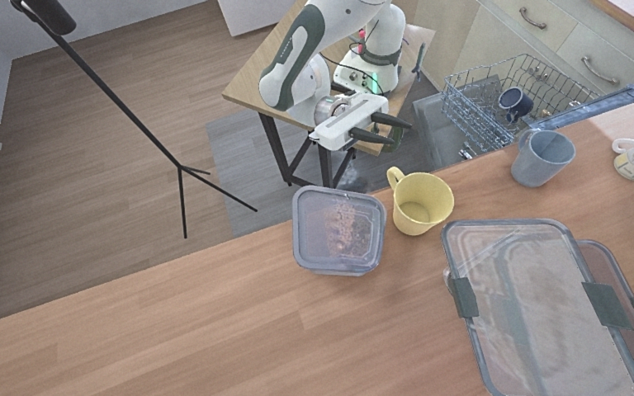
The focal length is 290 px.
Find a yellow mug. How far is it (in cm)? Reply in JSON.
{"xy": [431, 201], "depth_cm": 60.3}
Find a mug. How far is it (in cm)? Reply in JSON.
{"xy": [541, 144], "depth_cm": 62.8}
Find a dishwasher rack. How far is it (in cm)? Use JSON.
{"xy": [499, 135], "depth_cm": 115.1}
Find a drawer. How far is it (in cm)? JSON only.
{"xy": [537, 16], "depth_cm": 113.5}
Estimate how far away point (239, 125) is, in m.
2.001
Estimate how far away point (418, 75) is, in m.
1.025
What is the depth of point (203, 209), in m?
1.732
